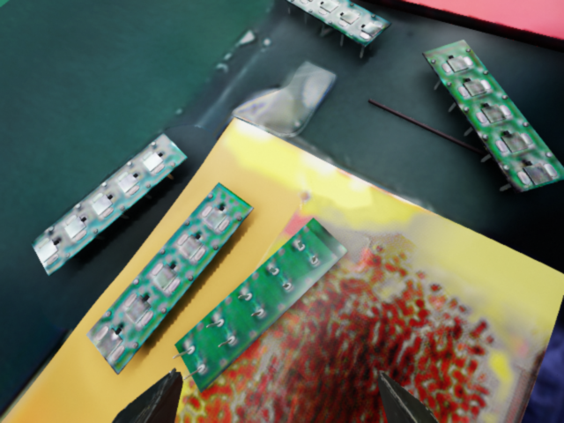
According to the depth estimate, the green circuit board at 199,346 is 178 mm from the camera.
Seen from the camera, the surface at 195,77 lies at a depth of 279 mm.
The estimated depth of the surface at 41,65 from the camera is 319 mm.
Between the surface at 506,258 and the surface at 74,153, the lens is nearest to the surface at 506,258.
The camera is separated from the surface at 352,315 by 175 mm.
